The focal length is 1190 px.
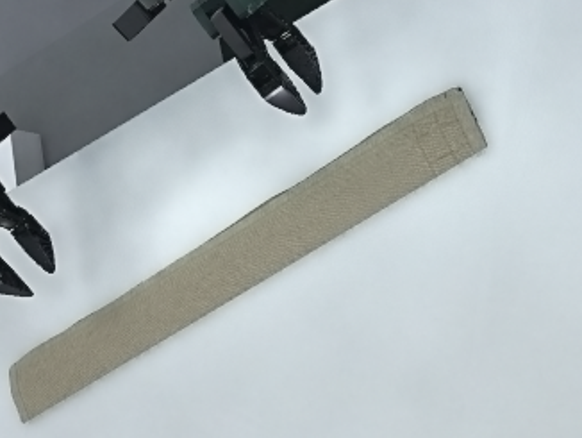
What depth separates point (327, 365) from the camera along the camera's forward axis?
4.367 feet

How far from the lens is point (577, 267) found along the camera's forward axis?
1.151m

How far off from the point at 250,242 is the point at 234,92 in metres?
0.194

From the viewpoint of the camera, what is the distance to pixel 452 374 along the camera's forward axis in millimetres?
1229

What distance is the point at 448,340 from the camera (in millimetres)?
1235

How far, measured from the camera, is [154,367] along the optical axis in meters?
1.500

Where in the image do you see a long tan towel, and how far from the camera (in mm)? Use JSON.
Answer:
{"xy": [393, 165], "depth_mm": 1286}

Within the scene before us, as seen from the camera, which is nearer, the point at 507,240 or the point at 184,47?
the point at 507,240

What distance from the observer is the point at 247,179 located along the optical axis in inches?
56.54

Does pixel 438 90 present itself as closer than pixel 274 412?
Yes

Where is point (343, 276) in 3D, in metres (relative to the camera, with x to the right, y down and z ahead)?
(0.059, 0.063, 1.329)

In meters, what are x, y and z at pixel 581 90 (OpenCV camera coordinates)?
(0.289, -0.128, 1.166)

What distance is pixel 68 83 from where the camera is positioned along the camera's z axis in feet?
9.473

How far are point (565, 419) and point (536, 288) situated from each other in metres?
0.127

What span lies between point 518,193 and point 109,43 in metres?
1.784

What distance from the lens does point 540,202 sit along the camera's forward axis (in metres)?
1.183

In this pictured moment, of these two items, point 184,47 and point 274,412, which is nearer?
point 274,412

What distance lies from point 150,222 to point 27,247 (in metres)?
0.175
